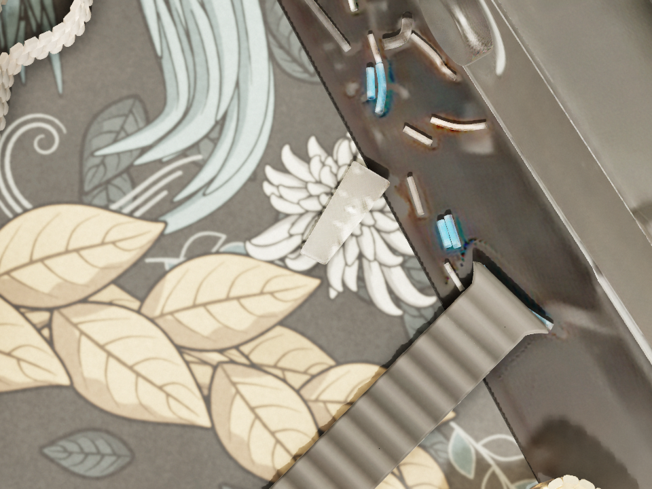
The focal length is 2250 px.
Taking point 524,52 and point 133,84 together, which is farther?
point 133,84

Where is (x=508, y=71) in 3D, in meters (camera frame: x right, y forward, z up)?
(0.051, 0.628, 0.048)

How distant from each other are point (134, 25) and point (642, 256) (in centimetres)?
16.8

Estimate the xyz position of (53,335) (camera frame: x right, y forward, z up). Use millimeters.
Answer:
(-78, 642, -26)

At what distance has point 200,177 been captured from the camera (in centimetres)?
65.6

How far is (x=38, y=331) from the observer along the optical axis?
0.642 m

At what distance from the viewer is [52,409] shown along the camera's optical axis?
0.637m

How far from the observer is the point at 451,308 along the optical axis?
64.8 centimetres

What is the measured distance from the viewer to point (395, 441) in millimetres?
637

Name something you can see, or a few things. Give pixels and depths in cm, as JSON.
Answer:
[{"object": "ribbed watch strap", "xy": [484, 341], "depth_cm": 64.7}, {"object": "long thin cylinder", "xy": [322, 15], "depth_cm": 67.1}, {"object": "flat rectangular plate", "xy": [355, 207], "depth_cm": 65.4}, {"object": "bent grey tube", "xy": [396, 41], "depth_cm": 66.9}]

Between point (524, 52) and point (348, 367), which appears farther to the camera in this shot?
point (348, 367)

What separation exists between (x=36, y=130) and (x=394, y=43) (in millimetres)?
109

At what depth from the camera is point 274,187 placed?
657mm

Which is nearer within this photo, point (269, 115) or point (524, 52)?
point (524, 52)

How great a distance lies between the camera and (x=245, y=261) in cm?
65.1

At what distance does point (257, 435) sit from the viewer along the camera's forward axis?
0.639 m

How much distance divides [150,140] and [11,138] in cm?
4.0
